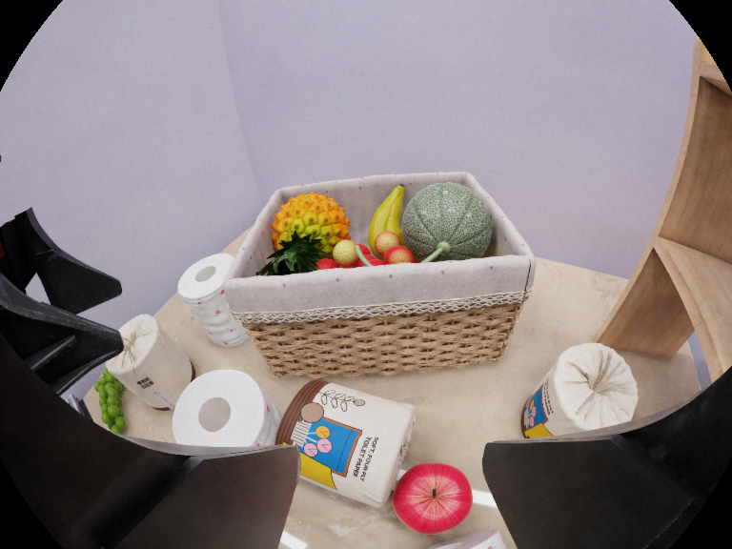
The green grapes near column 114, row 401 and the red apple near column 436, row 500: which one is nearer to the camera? the red apple
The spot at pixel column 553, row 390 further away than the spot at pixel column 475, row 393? no
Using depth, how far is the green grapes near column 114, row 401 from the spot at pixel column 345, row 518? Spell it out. four hundred fourteen millimetres
